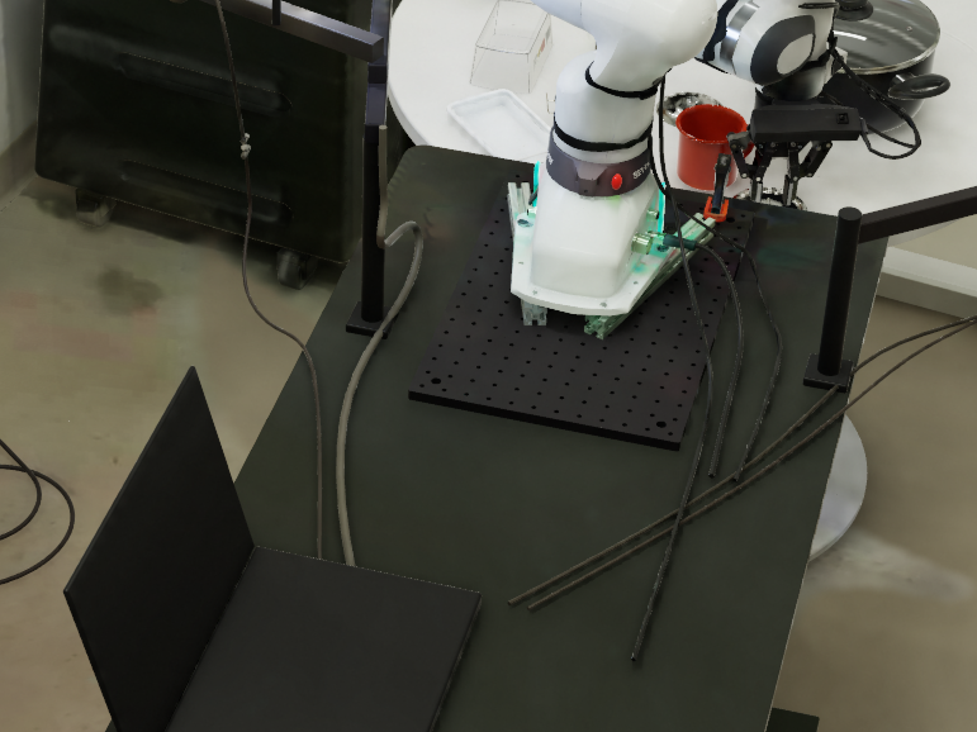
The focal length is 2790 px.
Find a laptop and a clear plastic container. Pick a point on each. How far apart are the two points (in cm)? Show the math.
Laptop: pixel (361, 717), depth ~ 265.5 cm
Clear plastic container: pixel (504, 41), depth ~ 378.3 cm
Offset across the image ~ 76.9 cm
Depth offset = 378.3 - 265.5 = 112.8 cm
Total distance = sqrt(offset across the image**2 + depth offset**2) = sqrt(76.9**2 + 112.8**2) = 136.5 cm
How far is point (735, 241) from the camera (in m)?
3.31
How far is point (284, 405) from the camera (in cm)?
305.7
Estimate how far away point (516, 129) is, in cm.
371.7
